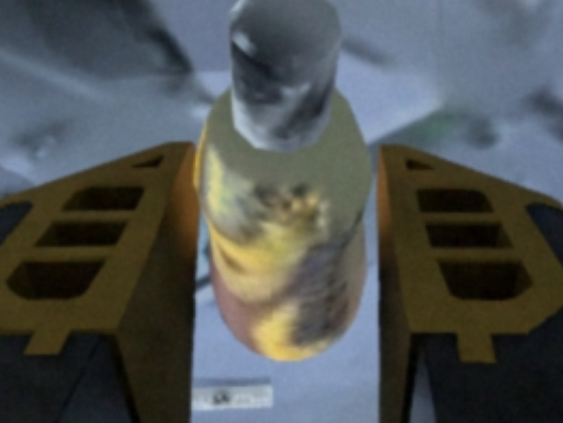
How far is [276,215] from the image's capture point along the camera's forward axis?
11.2 cm

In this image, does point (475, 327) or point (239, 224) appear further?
point (239, 224)

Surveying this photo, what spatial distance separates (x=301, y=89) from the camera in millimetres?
95

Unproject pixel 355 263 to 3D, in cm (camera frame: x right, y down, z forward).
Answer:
(1.3, 0.9, 13.6)

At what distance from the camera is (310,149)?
0.354 ft

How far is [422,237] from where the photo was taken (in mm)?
105

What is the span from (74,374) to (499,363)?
0.042 m

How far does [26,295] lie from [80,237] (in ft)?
0.041

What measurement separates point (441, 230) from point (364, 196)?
14 millimetres

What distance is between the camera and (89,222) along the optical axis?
11.2 cm

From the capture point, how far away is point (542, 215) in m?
0.111

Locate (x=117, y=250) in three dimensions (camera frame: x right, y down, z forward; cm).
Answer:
(-2.1, 0.5, 10.4)

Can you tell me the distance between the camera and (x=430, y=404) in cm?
8.1

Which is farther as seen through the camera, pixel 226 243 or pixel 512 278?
pixel 226 243

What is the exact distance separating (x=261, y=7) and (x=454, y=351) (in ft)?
0.148

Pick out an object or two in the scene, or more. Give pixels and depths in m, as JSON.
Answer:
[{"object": "stubby red yellow screwdriver", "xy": [295, 198], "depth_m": 0.109}, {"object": "small white strip", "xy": [248, 396], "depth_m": 0.341}]

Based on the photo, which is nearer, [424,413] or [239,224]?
[424,413]

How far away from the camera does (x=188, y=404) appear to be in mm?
134
